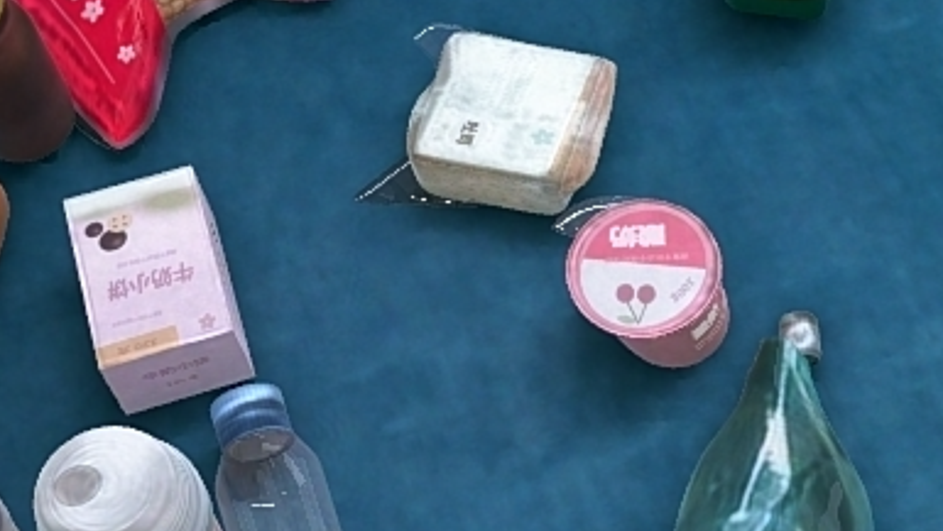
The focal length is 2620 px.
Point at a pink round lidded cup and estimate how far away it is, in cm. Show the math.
Pixel: (635, 297)
Edge pixels: (583, 225), (727, 329)
Size in the image = sqrt((727 - 583)^2 + (329 - 225)^2) = 178 px
Real size ≈ 9.0 cm
Distance from the camera = focal length * real size / size in the image = 2620 * 9.0 / 178 = 132.5 cm
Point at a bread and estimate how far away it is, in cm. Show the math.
Pixel: (495, 148)
Edge pixels: (495, 205), (521, 42)
Size in the image = sqrt((521 - 495)^2 + (205 - 42)^2) = 165 px
Real size ≈ 8.5 cm
Distance from the camera = focal length * real size / size in the image = 2620 * 8.5 / 165 = 135.0 cm
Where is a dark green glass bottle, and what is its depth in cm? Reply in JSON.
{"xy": [765, 524], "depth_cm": 117.3}
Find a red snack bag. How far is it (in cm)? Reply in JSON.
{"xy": [104, 1], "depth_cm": 136.6}
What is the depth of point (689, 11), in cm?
139.4
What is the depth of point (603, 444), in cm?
128.9
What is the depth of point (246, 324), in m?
1.322
